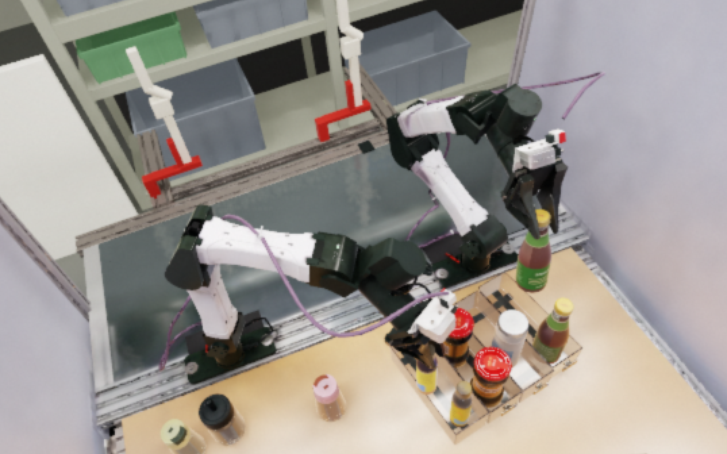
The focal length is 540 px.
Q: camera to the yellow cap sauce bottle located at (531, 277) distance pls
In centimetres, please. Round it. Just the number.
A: 103
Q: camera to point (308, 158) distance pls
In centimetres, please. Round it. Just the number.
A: 160
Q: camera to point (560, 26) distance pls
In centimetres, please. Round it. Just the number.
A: 123
